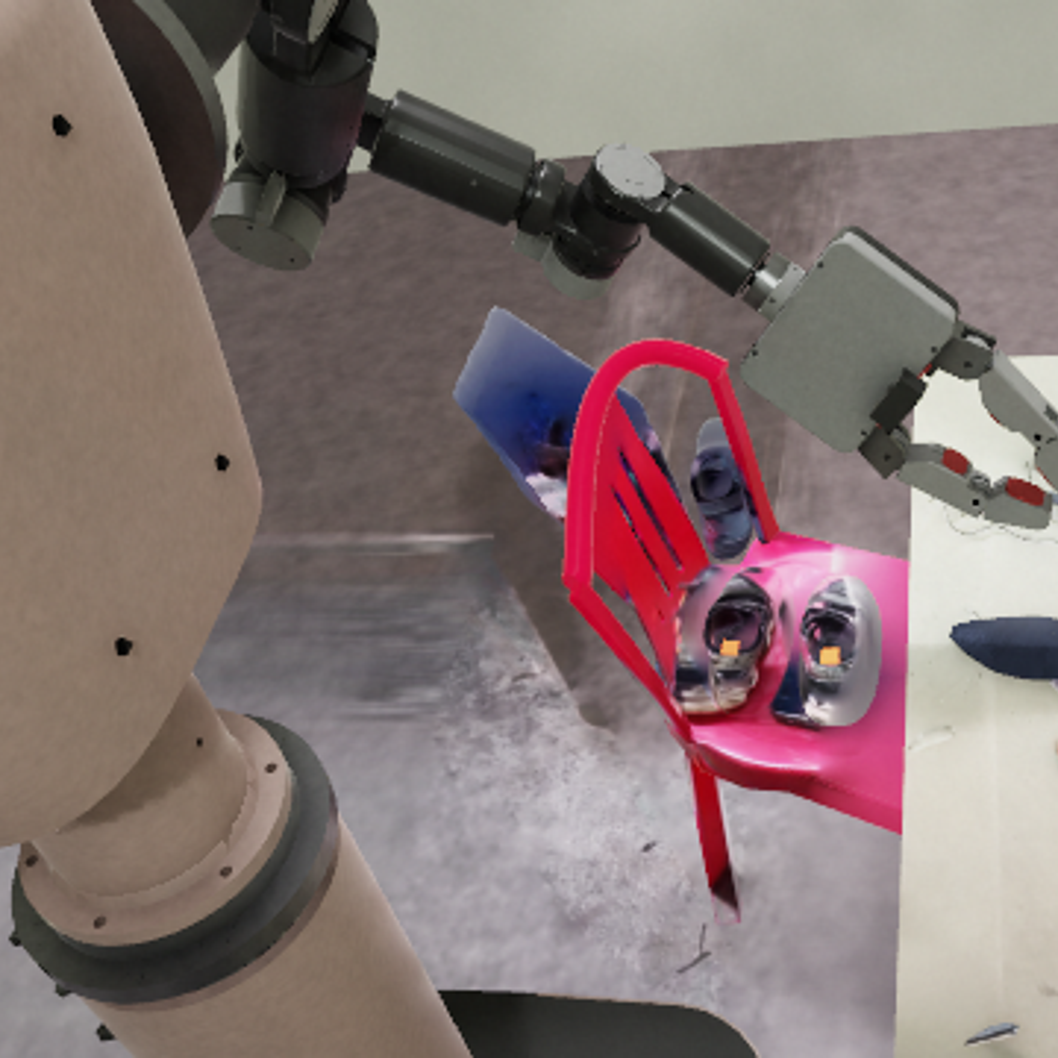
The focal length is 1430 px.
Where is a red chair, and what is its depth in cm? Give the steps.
Pixel: (850, 774)
Edge pixels: (633, 344), (844, 813)
Size in the image = sqrt((844 - 633)^2 + (813 - 344)^2) = 514 px
Real size ≈ 54.1 cm
Distance from the camera = focal length * real size / size in the image = 1430 * 54.1 / 514 = 150.5 cm
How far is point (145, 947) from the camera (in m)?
0.68
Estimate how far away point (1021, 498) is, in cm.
110.7
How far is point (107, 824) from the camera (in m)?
0.64
